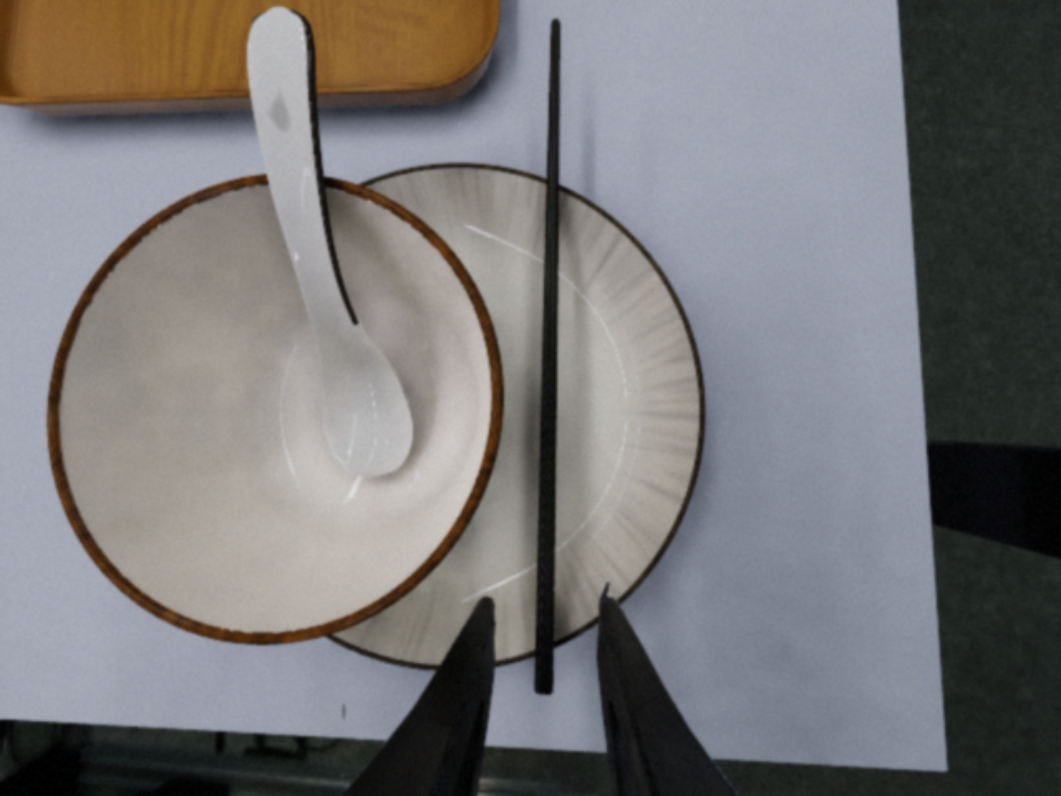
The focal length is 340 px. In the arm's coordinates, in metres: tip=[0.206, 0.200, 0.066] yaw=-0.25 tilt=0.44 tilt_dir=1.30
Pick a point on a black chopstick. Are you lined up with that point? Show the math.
Black chopstick: at (549, 418)
Going straight down, the gripper lands at: (547, 573)
Gap right in the image ≈ 0.000 m
Gap up in the image ≈ 0.050 m
Image right, in the arm's axes = (cos(yaw), sin(yaw)) = (cos(-0.25), sin(-0.25)) = (0.969, -0.247)
Image up, in the arm's axes = (-sin(yaw), cos(yaw)) = (0.247, 0.969)
Move = gap right × image right + gap up × image up = 0.000 × (0.969, -0.247) + 0.050 × (0.247, 0.969) = (0.012, 0.048) m
Target = tip + move = (0.206, 0.200) + (0.012, 0.048) = (0.218, 0.248) m
Distance to move = √(0.012² + 0.048²) = 0.049 m
Lined up (within 0.02 m)? 0.049 ≥ 0.02, so no
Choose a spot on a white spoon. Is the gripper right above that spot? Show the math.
White spoon: at (292, 158)
Going straight down, the gripper lands at: (547, 573)
Gap right in the image ≈ -0.064 m
Gap up in the image ≈ 0.112 m
Image right, in the arm's axes = (cos(yaw), sin(yaw)) = (cos(-0.25), sin(-0.25)) = (0.969, -0.247)
Image up, in the arm's axes = (-sin(yaw), cos(yaw)) = (0.247, 0.969)
Move = gap right × image right + gap up × image up = -0.064 × (0.969, -0.247) + 0.112 × (0.247, 0.969) = (-0.034, 0.124) m
Target = tip + move = (0.206, 0.200) + (-0.034, 0.124) = (0.172, 0.324) m
Distance to move = √((-0.034)² + 0.124²) = 0.129 m
Lined up (within 0.02 m)? 0.129 ≥ 0.02, so no
